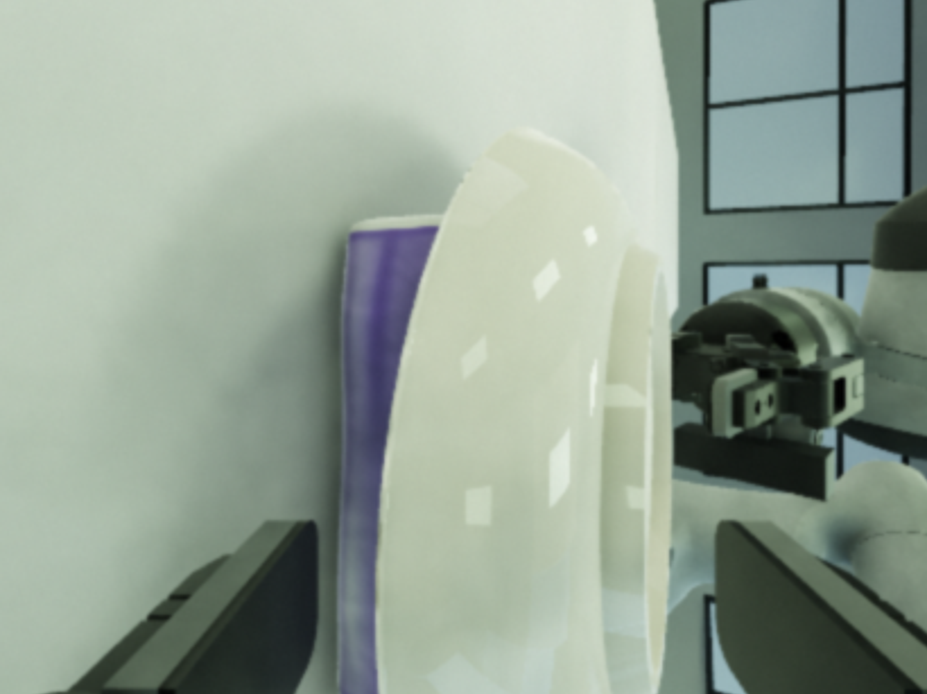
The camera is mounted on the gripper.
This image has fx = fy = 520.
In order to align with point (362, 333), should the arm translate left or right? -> left
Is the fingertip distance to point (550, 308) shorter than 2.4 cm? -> no
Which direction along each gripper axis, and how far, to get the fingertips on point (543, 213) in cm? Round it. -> right 1 cm, then up 6 cm, then forward 2 cm
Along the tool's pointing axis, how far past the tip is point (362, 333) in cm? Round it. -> 4 cm
